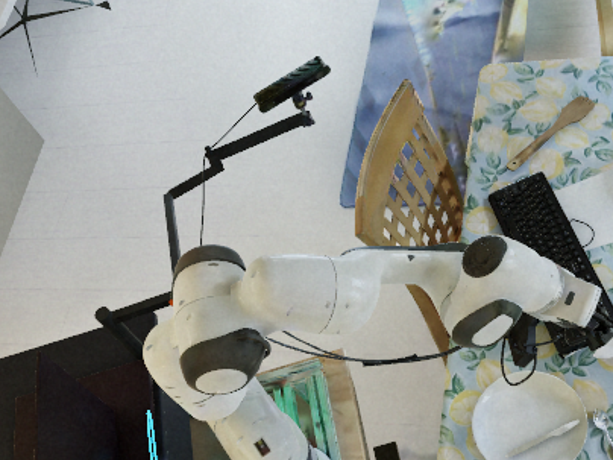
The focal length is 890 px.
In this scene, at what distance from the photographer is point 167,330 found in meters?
1.270

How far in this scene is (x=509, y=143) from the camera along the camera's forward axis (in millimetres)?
2104

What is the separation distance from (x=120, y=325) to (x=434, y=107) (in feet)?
6.003

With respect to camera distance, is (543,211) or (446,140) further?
(446,140)

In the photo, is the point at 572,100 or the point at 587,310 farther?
the point at 572,100

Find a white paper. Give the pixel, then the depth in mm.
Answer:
(610, 192), 1945 mm

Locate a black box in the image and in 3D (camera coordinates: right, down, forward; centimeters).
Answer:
(90, 427), at (-39.3, 35.9, 161.6)

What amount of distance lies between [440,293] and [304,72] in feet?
2.356

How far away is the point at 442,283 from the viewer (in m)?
1.341

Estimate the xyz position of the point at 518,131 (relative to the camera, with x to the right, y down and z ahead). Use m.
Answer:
(0.507, -0.236, 2.116)

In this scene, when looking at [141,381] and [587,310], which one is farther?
[141,381]

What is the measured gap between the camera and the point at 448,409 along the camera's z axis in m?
1.776

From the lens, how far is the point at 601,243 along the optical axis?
6.169 feet

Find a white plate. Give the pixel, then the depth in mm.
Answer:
(510, 407), 1729 mm

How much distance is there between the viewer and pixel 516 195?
198.8 centimetres

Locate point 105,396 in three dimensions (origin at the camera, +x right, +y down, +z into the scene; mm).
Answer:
(-402, 334, 1776)

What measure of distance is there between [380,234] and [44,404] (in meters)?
0.781

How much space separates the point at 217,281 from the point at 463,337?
0.374 meters

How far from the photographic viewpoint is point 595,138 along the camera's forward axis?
203.8 centimetres

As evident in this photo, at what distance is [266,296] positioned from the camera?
115.7cm
